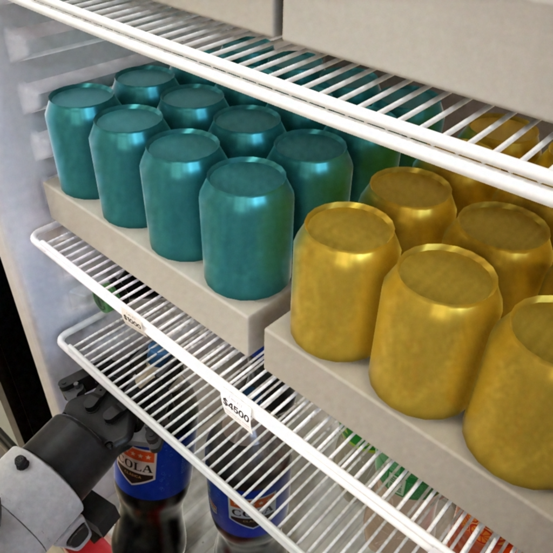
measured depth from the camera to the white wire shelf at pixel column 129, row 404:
58.4 centimeters
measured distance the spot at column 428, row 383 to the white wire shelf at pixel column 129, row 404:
34.3 centimeters
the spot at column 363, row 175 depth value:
47.9 centimeters
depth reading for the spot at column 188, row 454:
53.9 centimeters
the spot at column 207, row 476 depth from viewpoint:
53.2 centimeters
